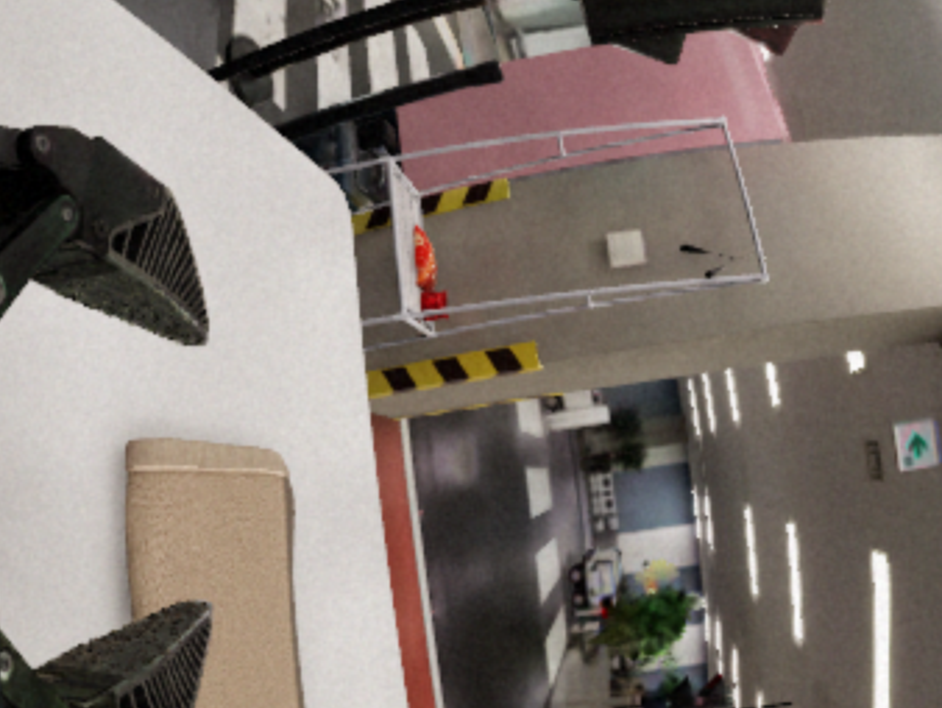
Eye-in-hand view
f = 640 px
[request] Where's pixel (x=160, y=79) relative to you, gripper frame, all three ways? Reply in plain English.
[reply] 13cm left, 25cm up and 13cm forward to get there.
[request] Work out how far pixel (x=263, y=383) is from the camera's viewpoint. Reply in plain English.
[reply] Its depth is about 45cm.
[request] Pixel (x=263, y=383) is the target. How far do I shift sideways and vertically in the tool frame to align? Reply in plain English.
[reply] The alignment correction needed for pixel (x=263, y=383) in gripper coordinates is 8cm left and 6cm up.
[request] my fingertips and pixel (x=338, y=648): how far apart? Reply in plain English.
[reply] Something like 34cm.
